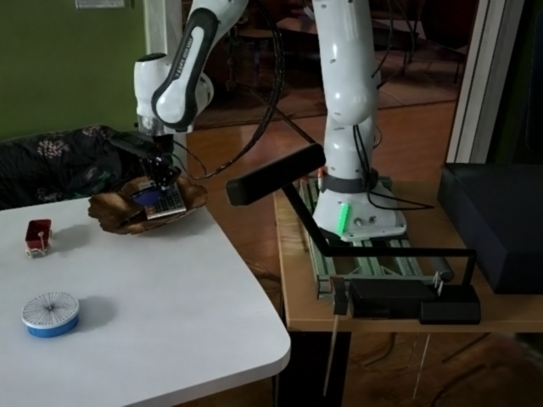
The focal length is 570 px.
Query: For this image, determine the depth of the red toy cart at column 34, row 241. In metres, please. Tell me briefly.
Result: 1.28 metres from the camera.
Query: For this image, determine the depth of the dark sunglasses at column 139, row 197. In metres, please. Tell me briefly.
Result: 1.43 metres from the camera.
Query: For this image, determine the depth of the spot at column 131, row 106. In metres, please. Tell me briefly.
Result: 2.08 metres from the camera.
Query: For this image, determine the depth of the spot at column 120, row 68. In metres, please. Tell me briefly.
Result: 2.01 metres from the camera.
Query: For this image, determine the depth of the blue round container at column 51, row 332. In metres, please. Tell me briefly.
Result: 1.07 metres from the camera.
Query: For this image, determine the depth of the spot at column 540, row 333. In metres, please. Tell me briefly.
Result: 2.27 metres from the camera.
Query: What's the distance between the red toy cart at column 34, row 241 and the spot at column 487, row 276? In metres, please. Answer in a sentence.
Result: I get 1.01 metres.
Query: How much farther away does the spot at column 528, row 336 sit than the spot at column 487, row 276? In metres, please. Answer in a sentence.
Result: It's 0.98 metres farther away.
